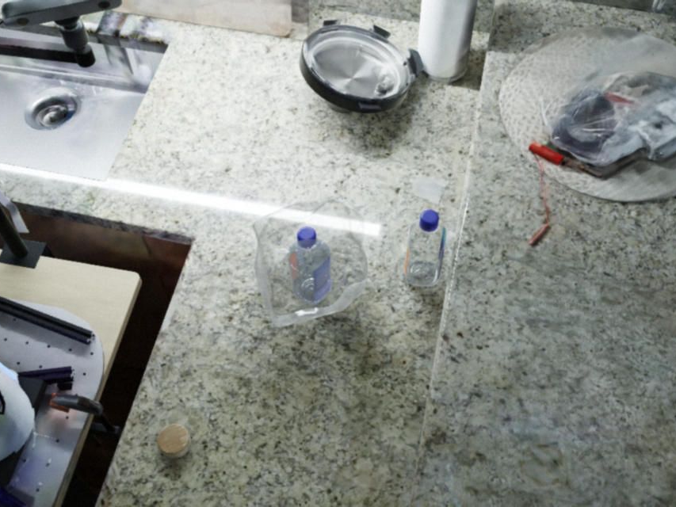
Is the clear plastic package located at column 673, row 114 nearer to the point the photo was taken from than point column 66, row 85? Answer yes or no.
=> Yes
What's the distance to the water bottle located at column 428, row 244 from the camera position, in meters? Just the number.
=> 1.32
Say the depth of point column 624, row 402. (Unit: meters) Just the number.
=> 1.19
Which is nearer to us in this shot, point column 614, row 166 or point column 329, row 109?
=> point column 614, row 166
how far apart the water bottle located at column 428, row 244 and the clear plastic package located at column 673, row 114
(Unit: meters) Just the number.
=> 0.52
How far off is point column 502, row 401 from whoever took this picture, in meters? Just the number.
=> 1.19
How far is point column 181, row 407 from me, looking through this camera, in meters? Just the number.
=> 1.32
